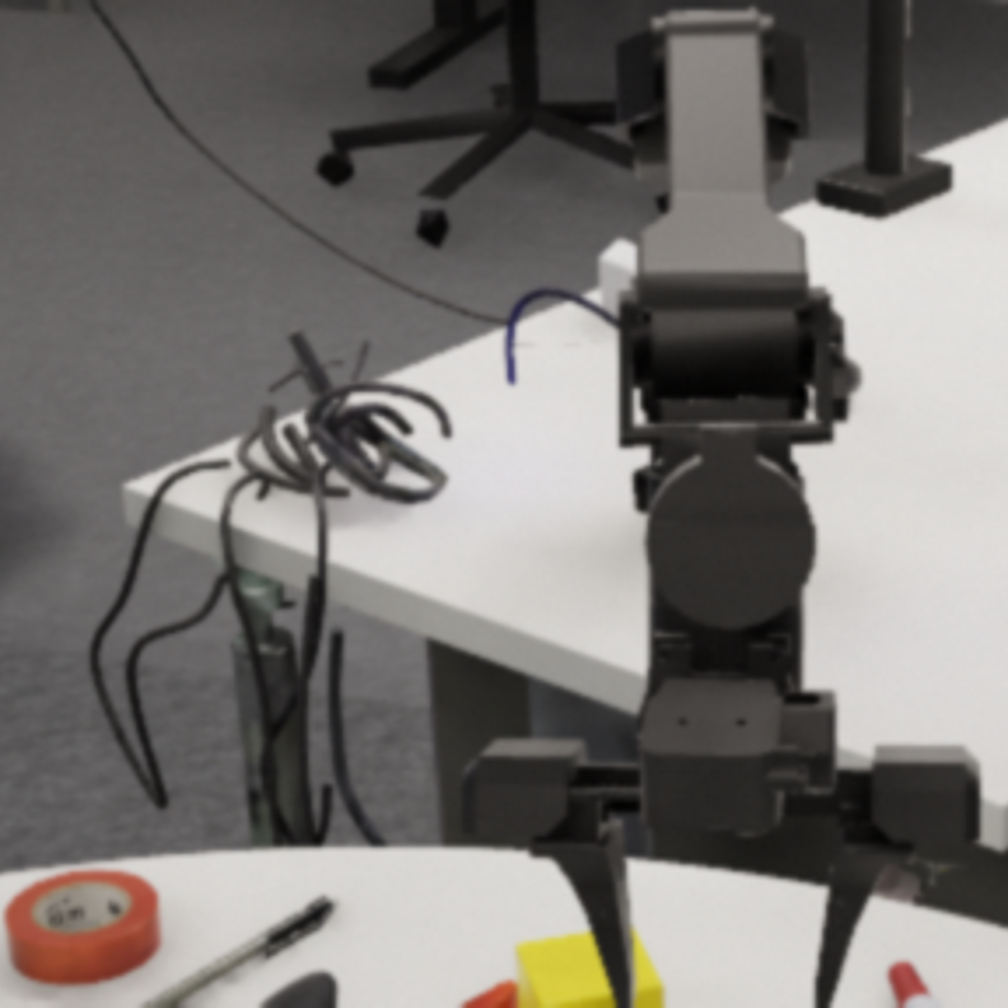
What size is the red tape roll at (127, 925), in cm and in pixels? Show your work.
True size ≈ 6.4 cm
Edge pixels: (7, 937), (160, 917)
Size in pixels = √((160 − 7)² + (937 − 917)²) = 154 px
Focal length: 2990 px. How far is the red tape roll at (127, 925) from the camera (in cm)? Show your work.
Depth = focal length × true size ÷ size in pixels = 2990 × 6.4 ÷ 154 = 124.3 cm
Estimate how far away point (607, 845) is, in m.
1.079
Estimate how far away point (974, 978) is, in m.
1.274
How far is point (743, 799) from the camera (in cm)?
101.7
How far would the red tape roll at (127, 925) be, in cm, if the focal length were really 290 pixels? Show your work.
Depth = focal length × true size ÷ size in pixels = 290 × 6.4 ÷ 154 = 12.1 cm
